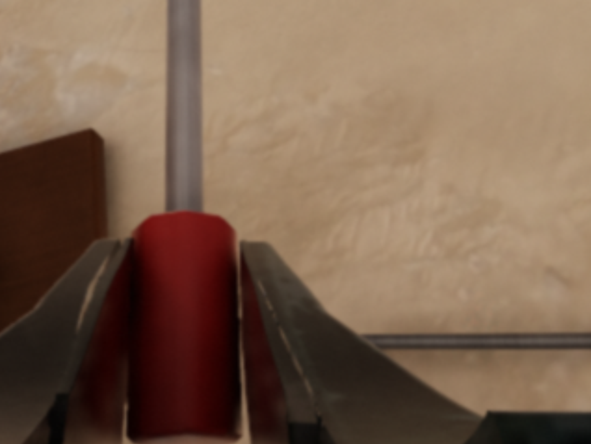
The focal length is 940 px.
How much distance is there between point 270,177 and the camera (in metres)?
0.283

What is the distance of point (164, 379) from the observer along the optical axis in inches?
5.45

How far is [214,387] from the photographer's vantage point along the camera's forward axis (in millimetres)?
140

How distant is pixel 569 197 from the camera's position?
10.14 inches

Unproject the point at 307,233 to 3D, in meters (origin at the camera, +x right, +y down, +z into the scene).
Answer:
(0.003, 0.003, 0.274)

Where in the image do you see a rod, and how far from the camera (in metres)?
(168, 301), 0.142 metres

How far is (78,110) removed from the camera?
31.2cm

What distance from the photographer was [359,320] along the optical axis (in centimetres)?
26.2

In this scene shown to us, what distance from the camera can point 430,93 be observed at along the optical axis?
279mm

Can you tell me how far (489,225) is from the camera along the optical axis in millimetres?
261
